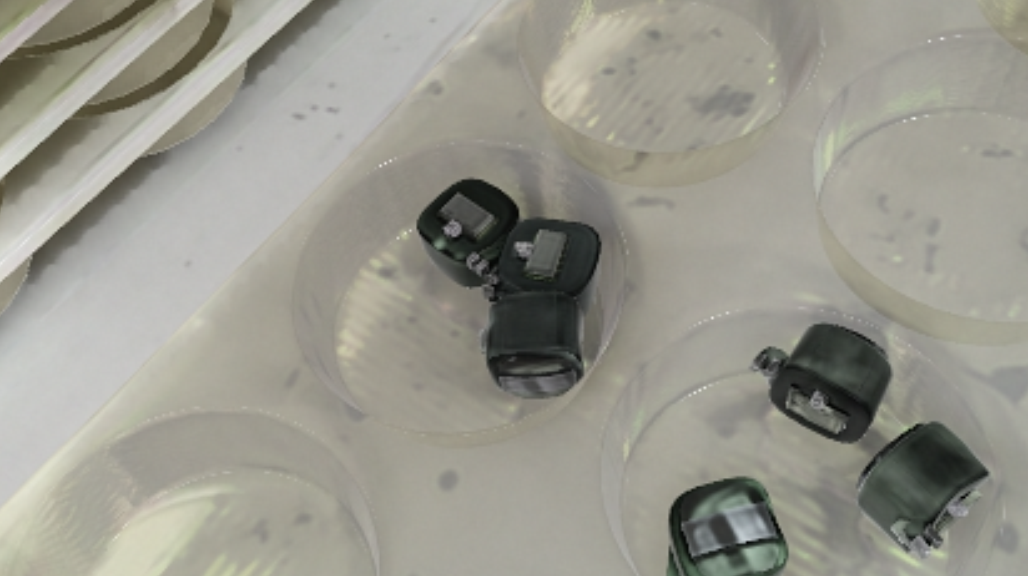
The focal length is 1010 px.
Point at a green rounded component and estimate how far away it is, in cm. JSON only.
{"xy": [734, 567], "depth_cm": 25.9}
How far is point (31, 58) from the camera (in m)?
0.344
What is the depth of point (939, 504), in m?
0.253
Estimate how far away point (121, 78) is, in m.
0.367
